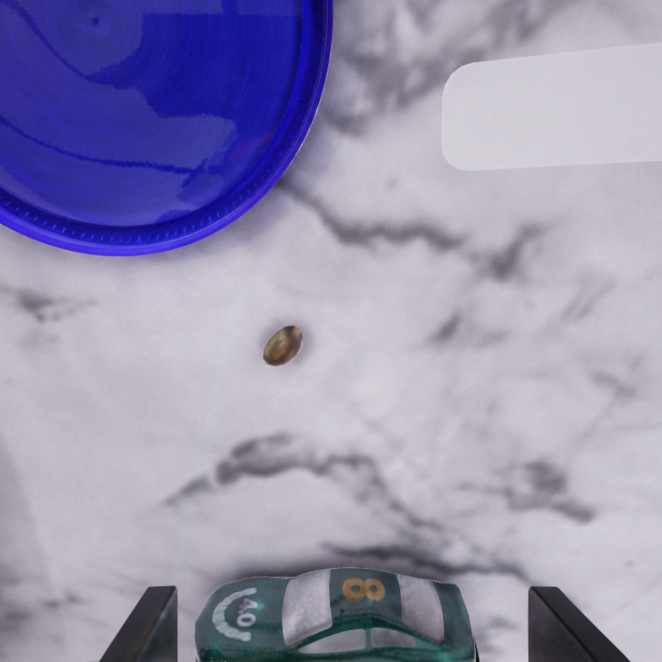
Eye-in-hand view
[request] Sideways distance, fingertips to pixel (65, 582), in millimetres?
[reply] 82 mm to the left
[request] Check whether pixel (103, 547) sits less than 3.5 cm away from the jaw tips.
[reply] no
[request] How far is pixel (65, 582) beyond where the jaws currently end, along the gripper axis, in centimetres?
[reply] 1.1 cm
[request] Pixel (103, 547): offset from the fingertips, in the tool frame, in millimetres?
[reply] 69 mm to the left / 11 mm up / 6 mm forward
